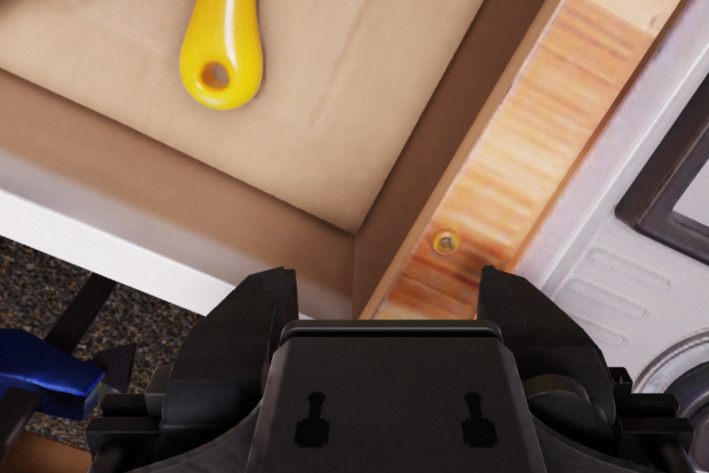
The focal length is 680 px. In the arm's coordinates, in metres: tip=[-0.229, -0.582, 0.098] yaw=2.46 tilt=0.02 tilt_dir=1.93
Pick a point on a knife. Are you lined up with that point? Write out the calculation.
Knife: pixel (211, 36)
Where the gripper would land: (380, 150)
Gap right in the picture ≈ -0.054 m
Gap up in the picture ≈ 0.043 m
Picture right, in the arm's axes = (cos(yaw), sin(yaw)) = (cos(2.46), sin(2.46)) = (-0.777, 0.630)
Picture up, in the arm's axes = (-sin(yaw), cos(yaw)) = (-0.630, -0.777)
Move = gap right × picture right + gap up × picture up = -0.054 × (-0.777, 0.630) + 0.043 × (-0.630, -0.777) = (0.015, -0.067) m
Target = tip + move = (-0.229, -0.582) + (0.015, -0.067) = (-0.214, -0.649) m
Length of the move = √(0.015² + (-0.067)²) = 0.069 m
Lined up (within 0.02 m)? 0.069 ≥ 0.02, so no
